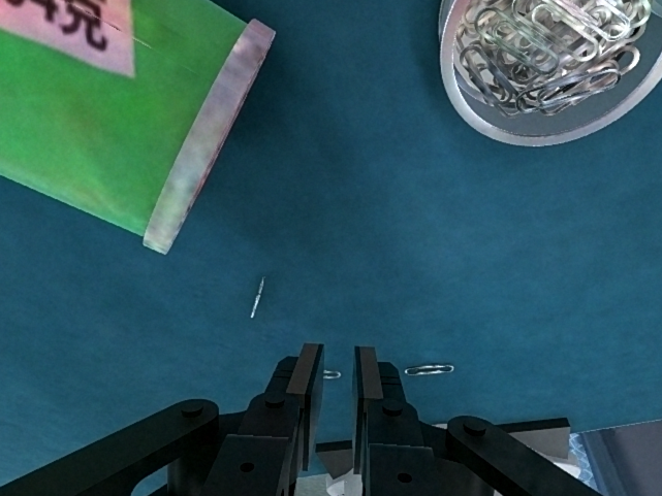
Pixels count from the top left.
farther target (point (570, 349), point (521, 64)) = Point (570, 349)
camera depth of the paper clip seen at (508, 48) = 12.3cm
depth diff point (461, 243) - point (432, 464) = 11.8cm
